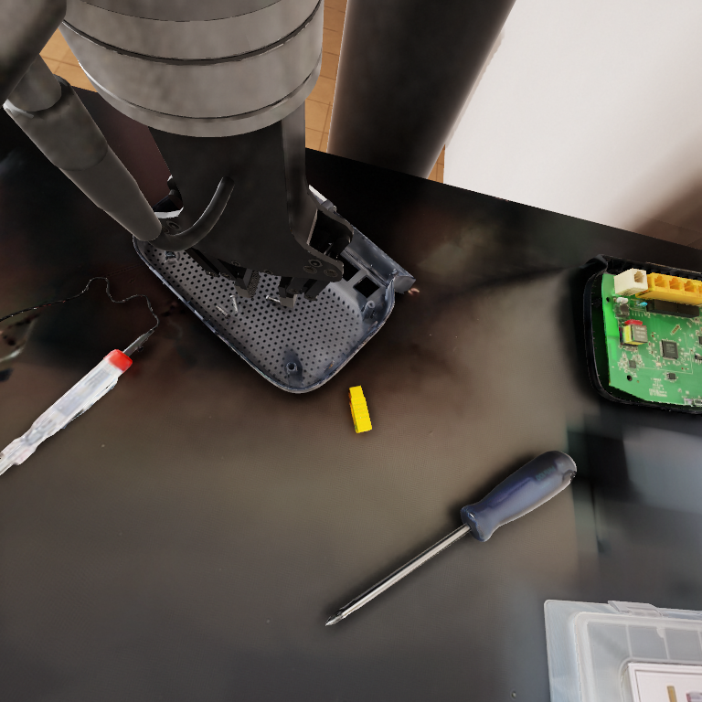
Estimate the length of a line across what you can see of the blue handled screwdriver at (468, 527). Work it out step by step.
Actual size ≈ 18.3 cm
Endpoints: (325, 623), (572, 458)
Apparent size = sqrt((572 - 325)^2 + (623 - 458)^2) = 297 px
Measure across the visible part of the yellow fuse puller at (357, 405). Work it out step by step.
Actual size ≈ 3.1 cm
Endpoints: (353, 386), (364, 431)
Apparent size = sqrt((364 - 353)^2 + (431 - 386)^2) = 46 px
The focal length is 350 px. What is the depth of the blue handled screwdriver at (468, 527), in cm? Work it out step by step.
Depth = focal length * actual size / apparent size = 350 * 18.3 / 297 = 21.6 cm
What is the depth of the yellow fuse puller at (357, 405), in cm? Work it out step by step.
Depth = focal length * actual size / apparent size = 350 * 3.1 / 46 = 23.6 cm
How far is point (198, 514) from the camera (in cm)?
20.4
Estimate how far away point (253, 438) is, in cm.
22.3
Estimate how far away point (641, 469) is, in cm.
26.7
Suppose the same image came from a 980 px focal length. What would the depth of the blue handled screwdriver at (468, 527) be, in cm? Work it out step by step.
Depth = focal length * actual size / apparent size = 980 * 18.3 / 297 = 60.4 cm
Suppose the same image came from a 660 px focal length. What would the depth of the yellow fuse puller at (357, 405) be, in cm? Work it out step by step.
Depth = focal length * actual size / apparent size = 660 * 3.1 / 46 = 44.5 cm
